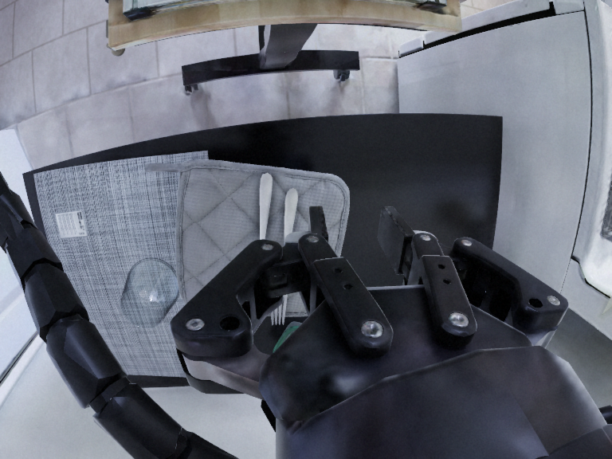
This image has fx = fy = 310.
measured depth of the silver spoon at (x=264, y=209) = 352 mm
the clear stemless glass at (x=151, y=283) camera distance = 397 mm
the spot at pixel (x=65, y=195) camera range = 414 mm
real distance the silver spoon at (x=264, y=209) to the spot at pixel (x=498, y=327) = 296 mm
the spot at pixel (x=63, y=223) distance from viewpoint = 427 mm
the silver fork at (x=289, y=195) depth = 357 mm
